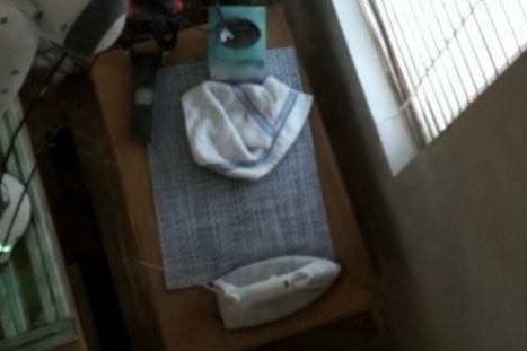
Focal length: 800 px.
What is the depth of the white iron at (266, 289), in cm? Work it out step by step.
Actual size ≈ 24.6 cm
Opposite edges: (217, 304), (342, 268)
Size in the image = √((342 − 217)² + (304 − 268)²) = 130 px
Distance from the camera = focal length × actual size / size in the image = 800 × 24.6 / 130 = 151.4 cm
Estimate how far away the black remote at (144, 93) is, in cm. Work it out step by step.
Actual size ≈ 18.6 cm
Opposite edges: (141, 141), (148, 53)
Size in the image = √((148 − 141)² + (141 − 53)²) = 88 px
Distance from the camera = focal length × actual size / size in the image = 800 × 18.6 / 88 = 169.1 cm
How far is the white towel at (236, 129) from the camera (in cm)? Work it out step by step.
Actual size ≈ 23.4 cm
Opposite edges: (187, 134), (303, 124)
Size in the image = √((303 − 187)² + (134 − 124)²) = 116 px
Distance from the camera = focal length × actual size / size in the image = 800 × 23.4 / 116 = 161.4 cm
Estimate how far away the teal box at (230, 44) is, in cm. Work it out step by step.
Actual size ≈ 10.7 cm
Opposite edges: (208, 44), (264, 44)
Size in the image = 264 − 208 = 56 px
Distance from the camera = focal length × actual size / size in the image = 800 × 10.7 / 56 = 152.9 cm
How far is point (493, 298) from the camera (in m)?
1.091
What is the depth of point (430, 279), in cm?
142.6
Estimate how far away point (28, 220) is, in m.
1.418
